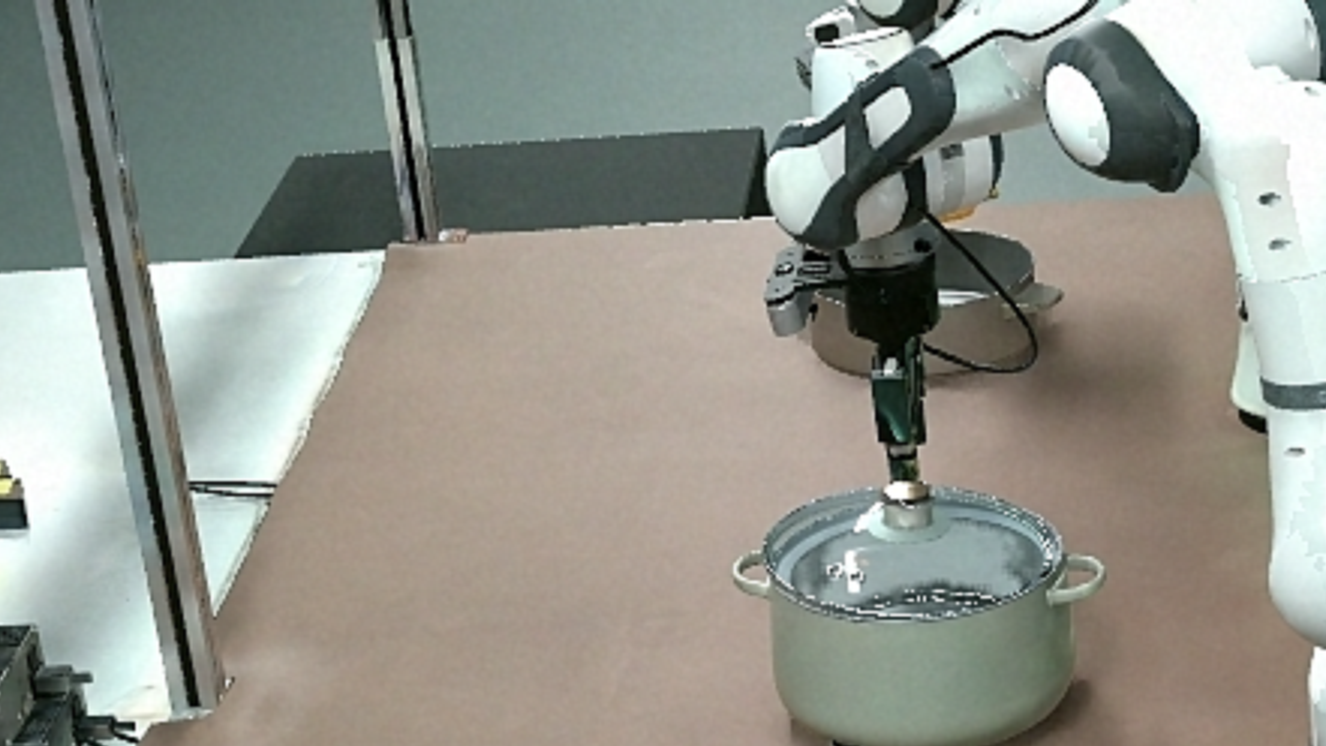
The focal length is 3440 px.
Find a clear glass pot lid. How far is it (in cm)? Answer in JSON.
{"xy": [909, 545], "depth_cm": 277.5}
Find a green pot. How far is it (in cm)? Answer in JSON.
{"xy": [981, 654], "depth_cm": 273.7}
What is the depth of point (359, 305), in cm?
389.2
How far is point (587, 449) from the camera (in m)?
3.432
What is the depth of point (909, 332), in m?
2.699
